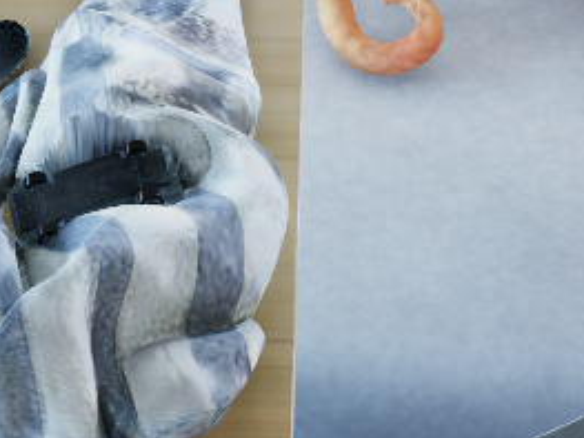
Question: Would you say the spot at pixel <349, 141> is behind the striped cloth seen at <49, 339>, depth-wise, from the camera's view?
Answer: yes

Question: is the spot at pixel <327, 247> further away than 6 ft from cam
Answer: yes

Question: Tell me the distance from the viewpoint to the spot at pixel <420, 281>.
Answer: Close to 8 ft.

Question: Give me the range from the camera to the spot at pixel <423, 345>.
Answer: Maybe 7 ft.

Question: Compute the norm of the vector from the spot at pixel <423, 345> to the spot at pixel <194, 254>.
Answer: They're about 3 ft apart.

